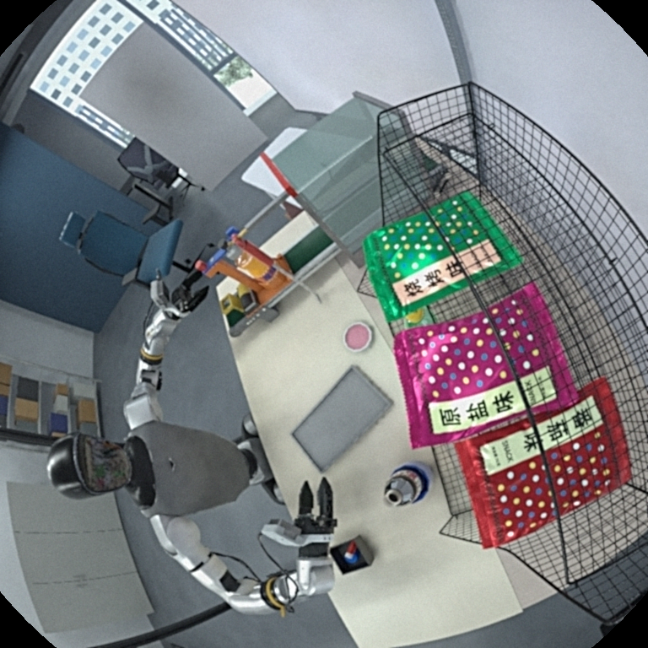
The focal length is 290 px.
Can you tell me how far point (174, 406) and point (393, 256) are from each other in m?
2.34

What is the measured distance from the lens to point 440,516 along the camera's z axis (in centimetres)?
44.6

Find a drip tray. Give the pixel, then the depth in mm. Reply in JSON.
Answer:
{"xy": [332, 418], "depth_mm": 619}

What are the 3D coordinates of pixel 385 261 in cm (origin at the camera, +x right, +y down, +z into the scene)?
(9.1, -9.2, 41.7)

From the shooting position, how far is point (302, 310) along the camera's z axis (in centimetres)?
74.5

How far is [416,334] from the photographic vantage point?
0.34 m

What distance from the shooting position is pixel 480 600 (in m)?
0.33

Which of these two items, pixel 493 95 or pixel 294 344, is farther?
pixel 294 344

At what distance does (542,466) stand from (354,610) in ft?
1.89

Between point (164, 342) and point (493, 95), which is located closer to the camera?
point (493, 95)

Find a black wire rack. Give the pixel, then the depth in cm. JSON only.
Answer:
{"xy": [418, 99], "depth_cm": 23.9}

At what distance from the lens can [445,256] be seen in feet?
1.18

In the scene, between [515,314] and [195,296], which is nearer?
[515,314]

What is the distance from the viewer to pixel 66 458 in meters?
0.28

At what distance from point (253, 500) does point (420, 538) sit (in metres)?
1.43

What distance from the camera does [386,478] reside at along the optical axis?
20.62 inches

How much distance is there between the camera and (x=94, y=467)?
0.32 m

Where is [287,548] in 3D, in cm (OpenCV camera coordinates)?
(-21.5, 131.9, 133.4)

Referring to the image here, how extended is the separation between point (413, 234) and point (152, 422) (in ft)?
1.98
